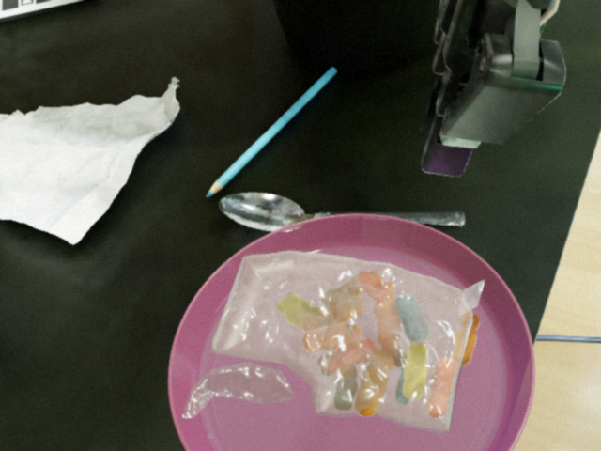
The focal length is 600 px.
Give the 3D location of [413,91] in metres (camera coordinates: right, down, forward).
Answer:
(0.093, -0.110, 0.490)

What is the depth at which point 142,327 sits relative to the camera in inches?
14.42

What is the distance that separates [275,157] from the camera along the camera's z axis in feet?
1.505

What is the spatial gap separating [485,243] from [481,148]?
0.091 metres

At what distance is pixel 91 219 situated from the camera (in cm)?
41.7

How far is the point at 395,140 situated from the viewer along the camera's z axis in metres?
0.452

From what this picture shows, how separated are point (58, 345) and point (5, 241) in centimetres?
11.6

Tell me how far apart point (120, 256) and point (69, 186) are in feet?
0.278

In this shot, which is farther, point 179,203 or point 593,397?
point 593,397

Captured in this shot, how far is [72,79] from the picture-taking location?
0.585m

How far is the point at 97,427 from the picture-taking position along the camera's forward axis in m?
0.324

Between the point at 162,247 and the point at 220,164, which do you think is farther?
the point at 220,164

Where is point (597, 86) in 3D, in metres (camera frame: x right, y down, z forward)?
(0.228, -0.106, 0.460)

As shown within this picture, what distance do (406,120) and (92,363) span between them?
28.5cm

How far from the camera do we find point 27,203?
44.7cm

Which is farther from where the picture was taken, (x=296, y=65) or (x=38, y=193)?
(x=296, y=65)

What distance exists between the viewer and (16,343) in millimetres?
372

